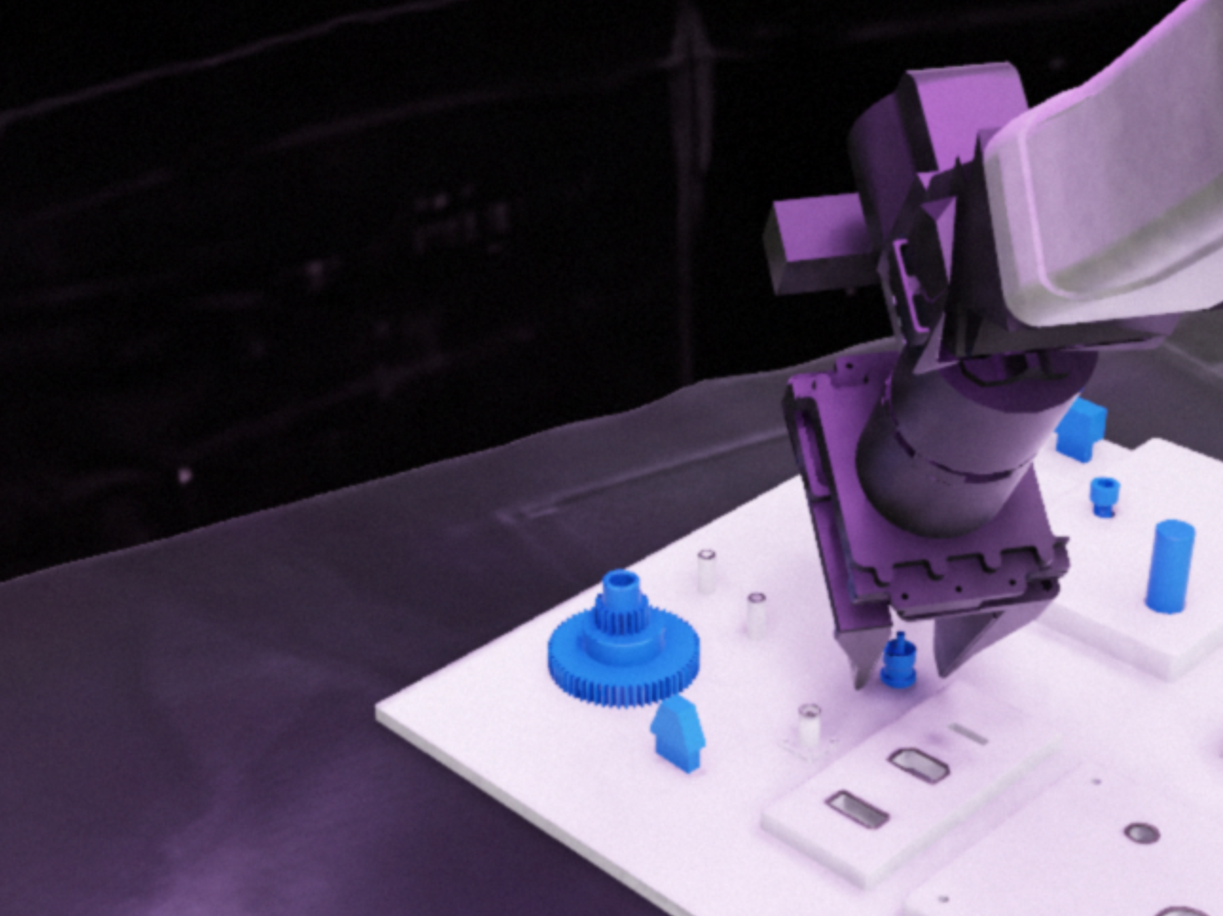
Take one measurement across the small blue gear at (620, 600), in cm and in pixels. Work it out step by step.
Actual span ~ 2.6 cm
Endpoints: (620, 569), (620, 634)
Span in pixels = 634 - 569 = 65 px
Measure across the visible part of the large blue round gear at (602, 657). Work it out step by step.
Actual span ~ 6.1 cm
Endpoints: (548, 657), (699, 657)
Span in pixels = 699 - 548 = 151 px
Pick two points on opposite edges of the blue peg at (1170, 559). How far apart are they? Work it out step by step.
Actual span ~ 3.9 cm
Endpoints: (1163, 614), (1177, 519)
Span in pixels = sqrt((1177 - 1163)**2 + (614 - 519)**2) = 96 px
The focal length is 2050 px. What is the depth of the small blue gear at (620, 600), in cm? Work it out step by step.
Distance = focal length * actual span / span in pixels = 2050 * 2.6 / 65 = 82.0 cm
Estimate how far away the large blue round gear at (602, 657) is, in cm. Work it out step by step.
Distance = focal length * actual span / span in pixels = 2050 * 6.1 / 151 = 82.8 cm
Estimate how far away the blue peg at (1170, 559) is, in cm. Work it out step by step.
Distance = focal length * actual span / span in pixels = 2050 * 3.9 / 96 = 83.3 cm
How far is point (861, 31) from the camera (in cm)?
157.6
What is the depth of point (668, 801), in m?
0.763
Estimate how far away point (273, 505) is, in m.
1.449
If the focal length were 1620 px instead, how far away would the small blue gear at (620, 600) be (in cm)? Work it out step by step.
Distance = focal length * actual span / span in pixels = 1620 * 2.6 / 65 = 64.8 cm
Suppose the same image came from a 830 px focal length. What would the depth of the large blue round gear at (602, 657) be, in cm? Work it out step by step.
Distance = focal length * actual span / span in pixels = 830 * 6.1 / 151 = 33.5 cm
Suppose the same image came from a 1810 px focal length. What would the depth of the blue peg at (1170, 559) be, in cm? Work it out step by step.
Distance = focal length * actual span / span in pixels = 1810 * 3.9 / 96 = 73.5 cm
